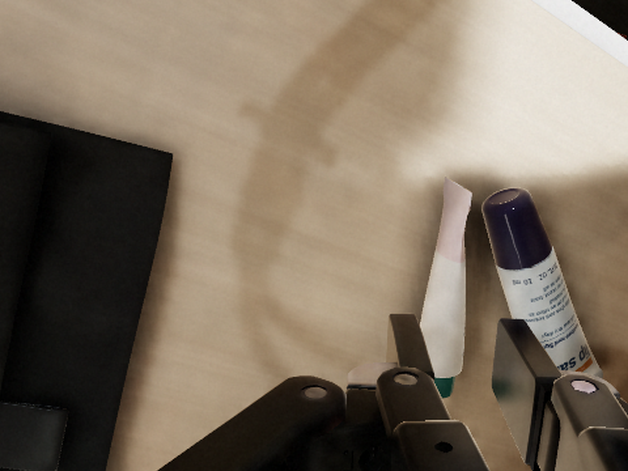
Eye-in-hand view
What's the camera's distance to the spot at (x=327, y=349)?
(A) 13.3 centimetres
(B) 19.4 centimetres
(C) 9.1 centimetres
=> (B) 19.4 centimetres
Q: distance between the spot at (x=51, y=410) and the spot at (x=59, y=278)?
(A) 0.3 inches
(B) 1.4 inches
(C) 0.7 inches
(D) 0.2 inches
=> (B) 1.4 inches
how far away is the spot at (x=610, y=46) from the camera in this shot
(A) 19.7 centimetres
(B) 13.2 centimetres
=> (A) 19.7 centimetres
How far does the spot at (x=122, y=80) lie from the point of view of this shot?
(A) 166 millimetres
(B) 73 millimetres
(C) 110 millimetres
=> (A) 166 millimetres
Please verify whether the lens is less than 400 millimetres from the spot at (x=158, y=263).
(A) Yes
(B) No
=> (A) Yes
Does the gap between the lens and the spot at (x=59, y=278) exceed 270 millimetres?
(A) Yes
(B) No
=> (B) No
